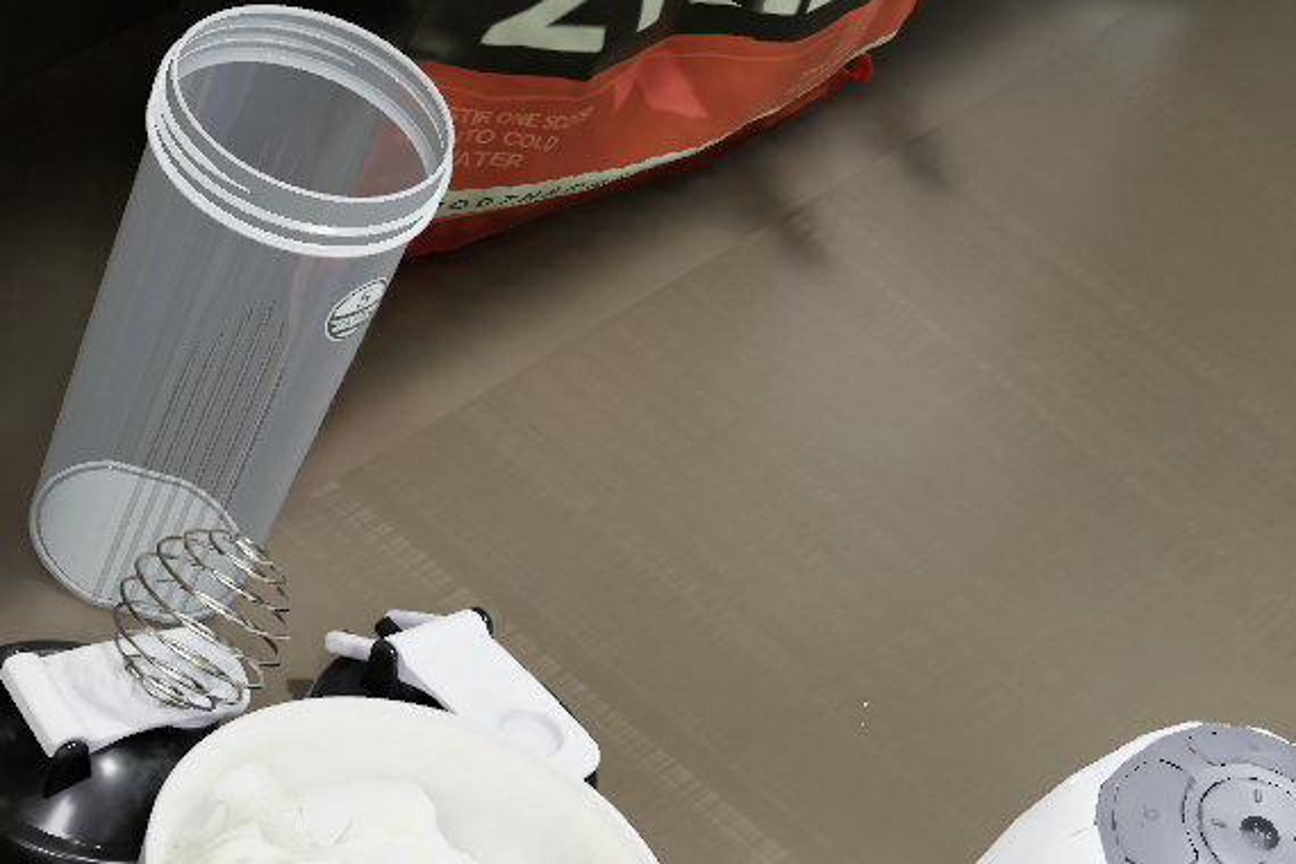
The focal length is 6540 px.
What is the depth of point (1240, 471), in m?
2.29
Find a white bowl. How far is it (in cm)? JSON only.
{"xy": [512, 806], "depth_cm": 195.2}
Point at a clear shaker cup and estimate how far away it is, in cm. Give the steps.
Location: (251, 212)
Opposite edges: (102, 278), (356, 352)
Apparent span = √((356 − 102)² + (352 − 278)²) = 265 px
Actual span ≈ 8.0 cm
Distance = focal length × actual span ÷ apparent span = 6540 × 8.0 ÷ 265 = 197.4 cm
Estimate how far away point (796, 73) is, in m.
2.25
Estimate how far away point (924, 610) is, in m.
2.17
